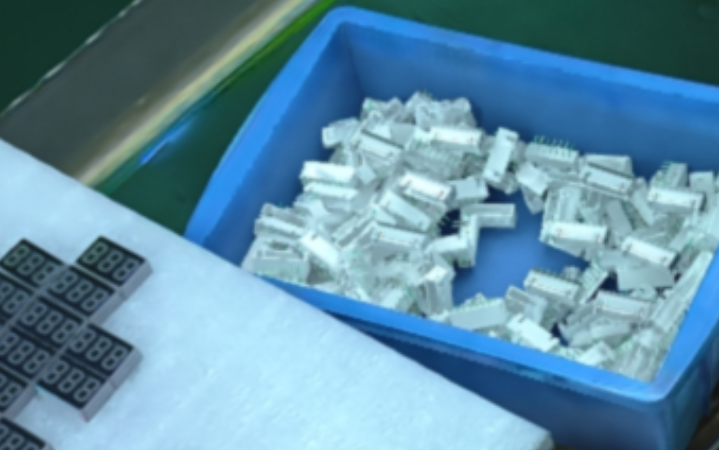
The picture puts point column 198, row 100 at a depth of 1.061 meters.
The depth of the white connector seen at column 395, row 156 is 0.966 meters.
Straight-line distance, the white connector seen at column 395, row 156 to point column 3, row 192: 0.144 meters.
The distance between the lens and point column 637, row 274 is 0.942 meters.
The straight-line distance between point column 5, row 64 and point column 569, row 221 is 1.269 meters.
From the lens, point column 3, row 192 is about 0.947 meters away.
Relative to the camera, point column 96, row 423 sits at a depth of 0.874 meters.
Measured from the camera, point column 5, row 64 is 2.150 meters away.
